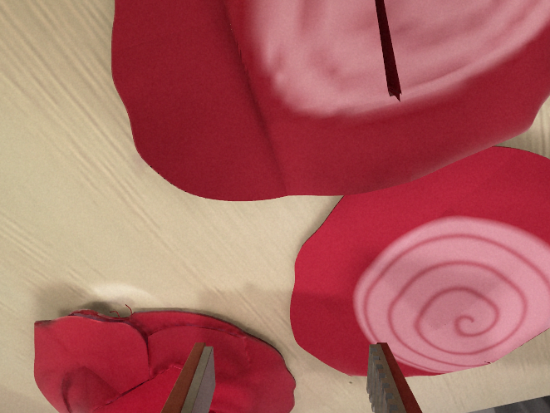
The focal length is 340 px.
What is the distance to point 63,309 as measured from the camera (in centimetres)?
21.8

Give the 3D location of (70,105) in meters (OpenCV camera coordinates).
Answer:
(-0.081, -0.040, 0.137)

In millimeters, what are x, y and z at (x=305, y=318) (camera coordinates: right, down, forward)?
(19, 70, 213)

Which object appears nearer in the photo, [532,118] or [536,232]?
[532,118]

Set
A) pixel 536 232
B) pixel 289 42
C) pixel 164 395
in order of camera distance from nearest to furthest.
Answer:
pixel 289 42
pixel 536 232
pixel 164 395

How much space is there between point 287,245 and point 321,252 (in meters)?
0.019

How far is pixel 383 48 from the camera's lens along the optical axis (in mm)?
87

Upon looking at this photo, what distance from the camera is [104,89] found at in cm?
13.3

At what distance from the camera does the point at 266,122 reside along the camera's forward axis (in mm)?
105

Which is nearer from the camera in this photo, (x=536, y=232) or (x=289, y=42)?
(x=289, y=42)

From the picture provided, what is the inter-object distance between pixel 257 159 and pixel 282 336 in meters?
0.164

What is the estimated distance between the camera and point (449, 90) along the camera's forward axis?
8.6 centimetres

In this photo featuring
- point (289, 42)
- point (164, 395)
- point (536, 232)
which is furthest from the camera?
point (164, 395)

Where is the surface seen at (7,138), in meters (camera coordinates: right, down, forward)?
(-0.112, -0.029, 0.146)

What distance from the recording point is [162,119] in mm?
97

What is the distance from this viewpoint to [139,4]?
0.096 m

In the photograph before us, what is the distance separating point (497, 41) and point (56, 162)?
6.69 inches

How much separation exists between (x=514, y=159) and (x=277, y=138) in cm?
10.5

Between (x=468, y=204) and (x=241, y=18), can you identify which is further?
(x=468, y=204)

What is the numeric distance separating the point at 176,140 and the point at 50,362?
0.200 meters

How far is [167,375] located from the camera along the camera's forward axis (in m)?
0.206

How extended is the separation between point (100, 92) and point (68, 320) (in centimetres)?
13.2

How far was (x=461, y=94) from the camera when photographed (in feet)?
0.283
